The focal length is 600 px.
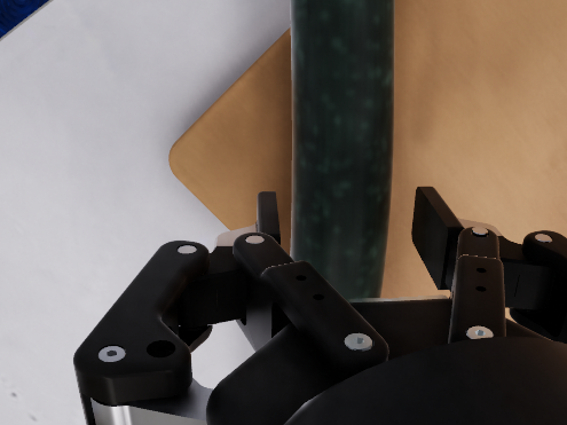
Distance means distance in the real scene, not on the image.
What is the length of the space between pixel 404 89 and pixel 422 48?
1.8 centimetres

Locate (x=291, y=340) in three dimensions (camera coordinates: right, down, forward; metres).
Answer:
(0.002, 0.027, 0.126)

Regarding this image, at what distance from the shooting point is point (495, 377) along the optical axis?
0.243ft

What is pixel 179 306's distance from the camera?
15.9 cm

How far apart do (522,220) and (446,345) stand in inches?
7.34

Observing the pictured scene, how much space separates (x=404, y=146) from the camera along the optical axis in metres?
0.242

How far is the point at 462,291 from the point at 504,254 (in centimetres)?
4.1

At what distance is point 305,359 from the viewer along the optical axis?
12.0cm

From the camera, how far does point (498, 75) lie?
0.759ft

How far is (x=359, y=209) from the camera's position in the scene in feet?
0.689

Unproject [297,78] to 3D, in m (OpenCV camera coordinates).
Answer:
(0.005, -0.046, 0.206)

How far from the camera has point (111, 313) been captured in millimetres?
129

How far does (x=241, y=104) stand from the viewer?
9.45 inches

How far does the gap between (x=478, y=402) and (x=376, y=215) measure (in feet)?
0.480

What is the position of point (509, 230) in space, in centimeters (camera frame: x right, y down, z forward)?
(9.8, 0.9, 25.1)

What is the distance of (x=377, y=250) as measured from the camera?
0.221 meters
